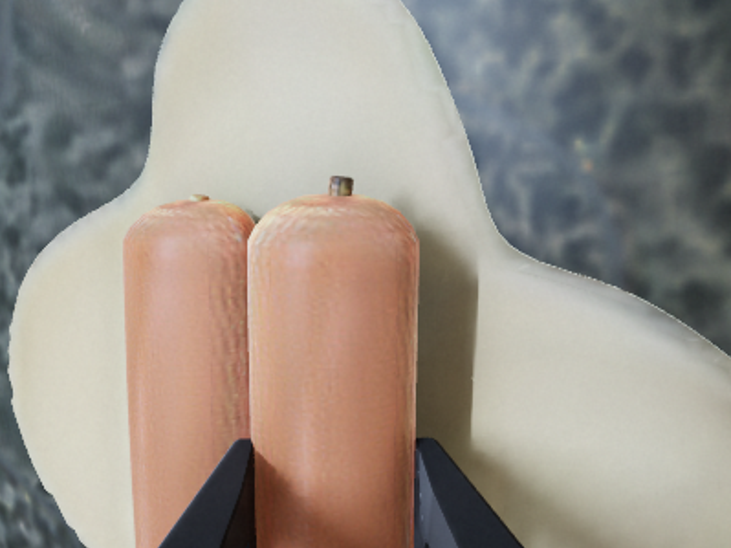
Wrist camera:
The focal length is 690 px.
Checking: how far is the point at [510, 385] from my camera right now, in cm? 11
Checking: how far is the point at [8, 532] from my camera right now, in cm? 17
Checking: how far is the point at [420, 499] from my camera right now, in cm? 10
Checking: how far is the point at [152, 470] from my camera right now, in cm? 12
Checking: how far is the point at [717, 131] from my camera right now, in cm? 10
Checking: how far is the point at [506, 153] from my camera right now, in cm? 11
